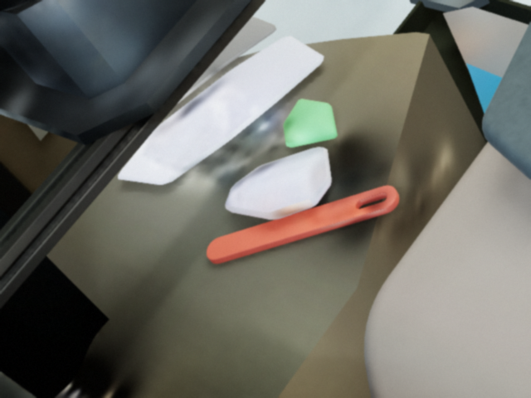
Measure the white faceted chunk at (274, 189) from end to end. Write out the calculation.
True size ≈ 9.5 cm
Edge pixels: (225, 206), (330, 172)
Size in the image = sqrt((330 - 225)^2 + (206 - 172)^2) = 110 px
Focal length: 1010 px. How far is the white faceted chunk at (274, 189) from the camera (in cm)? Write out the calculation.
Depth = focal length * true size / size in the image = 1010 * 9.5 / 110 = 87.2 cm
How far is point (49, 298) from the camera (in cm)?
81.2
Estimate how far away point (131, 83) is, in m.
0.544
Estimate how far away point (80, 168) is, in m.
0.531
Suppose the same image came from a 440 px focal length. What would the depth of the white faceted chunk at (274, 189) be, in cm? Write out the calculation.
Depth = focal length * true size / size in the image = 440 * 9.5 / 110 = 38.0 cm
